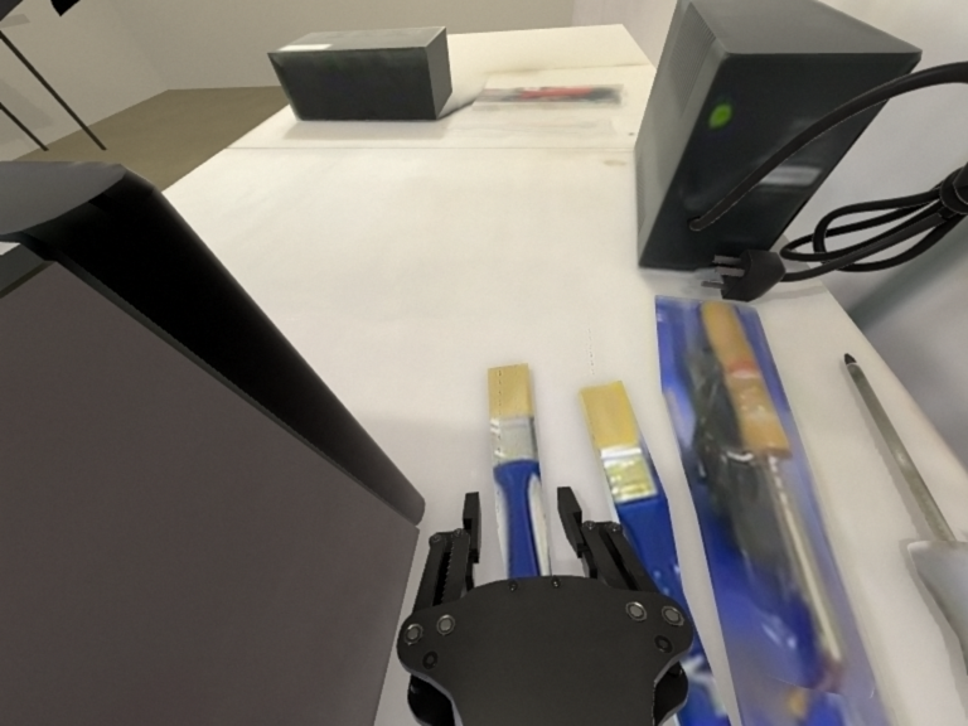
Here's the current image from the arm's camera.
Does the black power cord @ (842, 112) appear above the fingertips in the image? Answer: yes
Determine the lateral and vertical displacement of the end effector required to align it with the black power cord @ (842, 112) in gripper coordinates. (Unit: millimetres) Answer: 167 right and 200 up
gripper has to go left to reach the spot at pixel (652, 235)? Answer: no
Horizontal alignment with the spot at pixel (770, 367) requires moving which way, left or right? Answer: right
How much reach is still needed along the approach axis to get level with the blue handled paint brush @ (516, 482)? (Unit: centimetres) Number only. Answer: 1.0
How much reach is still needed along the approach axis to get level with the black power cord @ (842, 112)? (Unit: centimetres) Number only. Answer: 4.6
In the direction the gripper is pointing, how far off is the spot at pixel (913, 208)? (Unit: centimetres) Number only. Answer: 9.5
